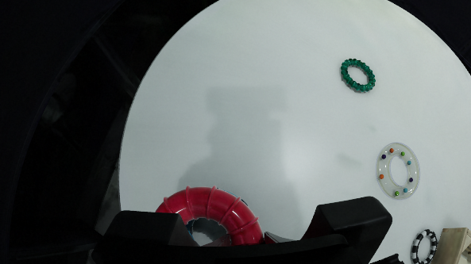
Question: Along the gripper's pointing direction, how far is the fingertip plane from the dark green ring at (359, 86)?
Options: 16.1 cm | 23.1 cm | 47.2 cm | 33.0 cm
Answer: 16.1 cm

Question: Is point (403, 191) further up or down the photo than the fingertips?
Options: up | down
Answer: up

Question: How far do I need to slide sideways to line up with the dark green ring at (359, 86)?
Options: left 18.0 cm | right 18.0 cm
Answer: right 18.0 cm

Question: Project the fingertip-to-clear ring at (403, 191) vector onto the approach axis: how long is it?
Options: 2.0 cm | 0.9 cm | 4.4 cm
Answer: 4.4 cm

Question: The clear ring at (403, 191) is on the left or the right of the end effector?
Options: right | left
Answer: right

